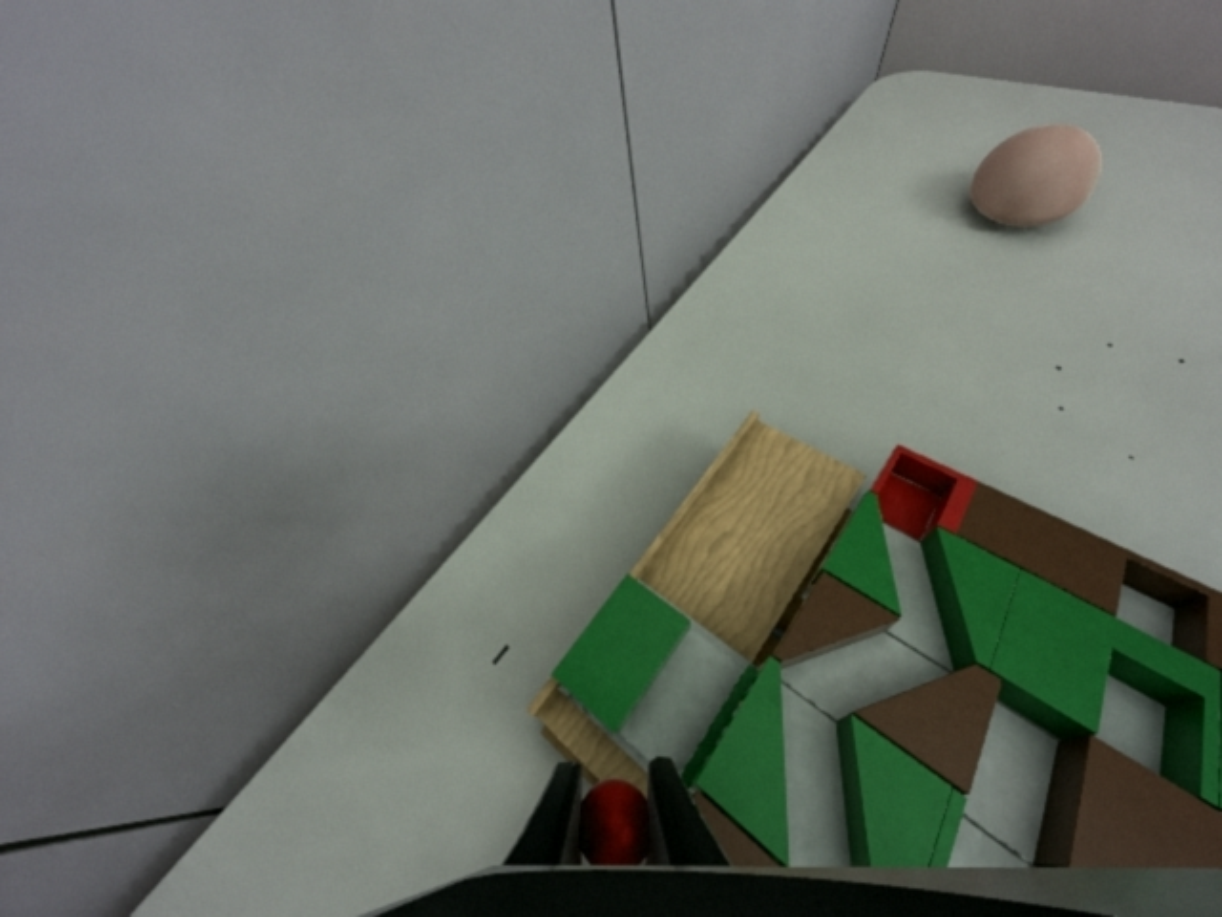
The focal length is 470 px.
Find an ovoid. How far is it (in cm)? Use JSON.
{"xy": [1060, 167], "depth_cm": 29.4}
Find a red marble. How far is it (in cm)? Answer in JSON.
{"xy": [613, 807], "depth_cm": 10.5}
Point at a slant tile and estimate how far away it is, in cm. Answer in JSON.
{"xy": [905, 579], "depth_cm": 19.1}
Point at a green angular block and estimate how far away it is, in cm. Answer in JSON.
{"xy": [1047, 660], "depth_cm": 15.7}
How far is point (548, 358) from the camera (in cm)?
29.7
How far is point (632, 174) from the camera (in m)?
0.28
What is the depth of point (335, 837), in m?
0.21
